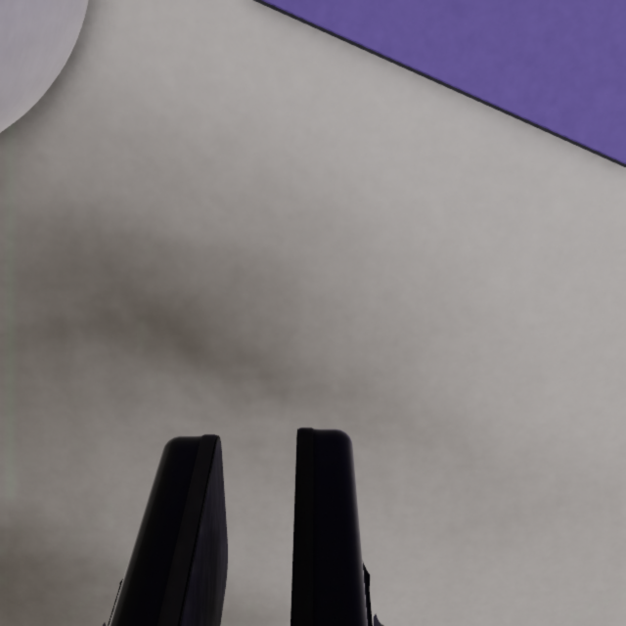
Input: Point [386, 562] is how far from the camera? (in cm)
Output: Looks like 21.1 cm.
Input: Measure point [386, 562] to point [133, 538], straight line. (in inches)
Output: Best guess: 2.8 in.
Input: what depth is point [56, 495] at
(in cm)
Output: I'd say 20.2 cm.
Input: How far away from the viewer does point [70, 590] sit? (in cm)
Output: The depth is 21.7 cm.
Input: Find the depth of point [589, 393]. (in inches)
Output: That's 7.4 in.
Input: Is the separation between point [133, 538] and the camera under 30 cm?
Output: yes
